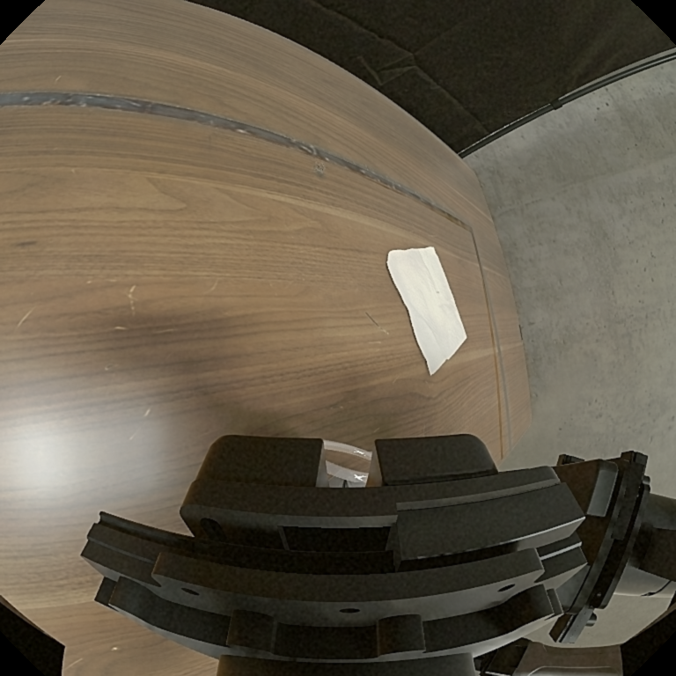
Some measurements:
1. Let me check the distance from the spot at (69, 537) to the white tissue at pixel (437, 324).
Approximately 431 mm.
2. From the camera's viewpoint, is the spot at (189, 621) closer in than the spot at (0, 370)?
yes
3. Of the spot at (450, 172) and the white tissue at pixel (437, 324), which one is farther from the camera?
That would be the spot at (450, 172).
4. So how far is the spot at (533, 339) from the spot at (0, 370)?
About 913 mm, straight-line.
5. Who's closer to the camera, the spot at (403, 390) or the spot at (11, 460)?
The spot at (11, 460) is in front.
